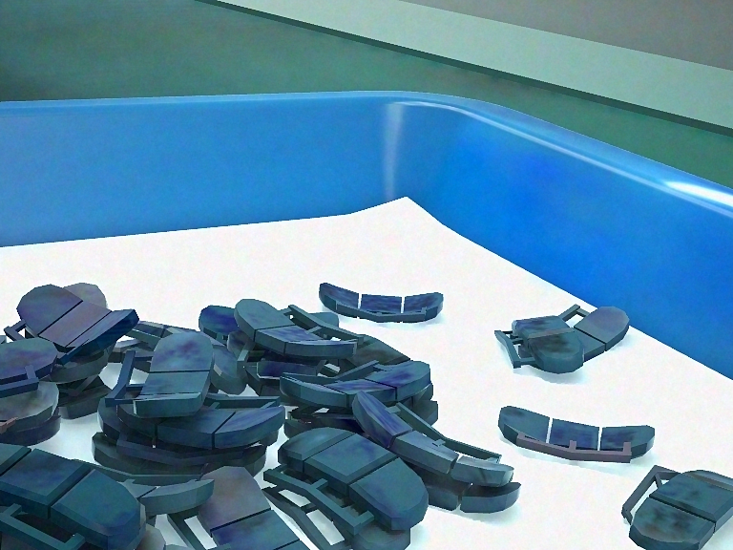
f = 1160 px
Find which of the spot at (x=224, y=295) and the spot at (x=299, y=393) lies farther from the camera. the spot at (x=224, y=295)
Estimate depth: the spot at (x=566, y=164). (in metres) 0.300 m
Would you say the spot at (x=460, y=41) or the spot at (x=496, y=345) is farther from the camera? the spot at (x=460, y=41)
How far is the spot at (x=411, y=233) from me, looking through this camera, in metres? 0.324 m
